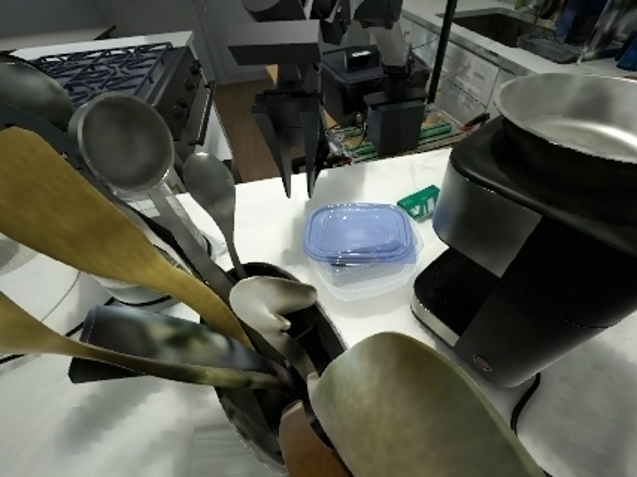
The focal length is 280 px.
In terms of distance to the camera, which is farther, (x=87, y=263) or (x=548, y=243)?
(x=87, y=263)

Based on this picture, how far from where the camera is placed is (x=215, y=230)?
54.9 cm

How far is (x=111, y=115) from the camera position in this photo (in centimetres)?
22.6

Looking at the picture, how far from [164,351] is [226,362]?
5.4cm

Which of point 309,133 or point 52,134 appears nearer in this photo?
point 52,134

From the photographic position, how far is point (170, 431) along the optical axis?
1.092 ft

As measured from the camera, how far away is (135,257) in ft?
0.713

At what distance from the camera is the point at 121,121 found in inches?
9.17

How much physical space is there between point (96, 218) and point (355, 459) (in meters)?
0.211

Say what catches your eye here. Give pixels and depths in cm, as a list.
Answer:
- blue lid (358, 233): 40.7 cm
- metal ladle (136, 142): 24.5 cm
- round metal bowl (548, 117): 22.7 cm

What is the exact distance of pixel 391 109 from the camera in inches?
32.55

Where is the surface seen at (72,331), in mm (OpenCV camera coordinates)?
(-349, 133, 431)

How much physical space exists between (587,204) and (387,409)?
0.584 ft

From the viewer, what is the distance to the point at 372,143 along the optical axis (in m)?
0.991

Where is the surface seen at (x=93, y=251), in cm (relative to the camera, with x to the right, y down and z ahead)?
(-15.0, 0.8, 20.2)

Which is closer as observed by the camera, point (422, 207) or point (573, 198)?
point (573, 198)

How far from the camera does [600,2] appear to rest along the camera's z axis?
93.7 cm

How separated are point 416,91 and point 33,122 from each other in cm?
91.9
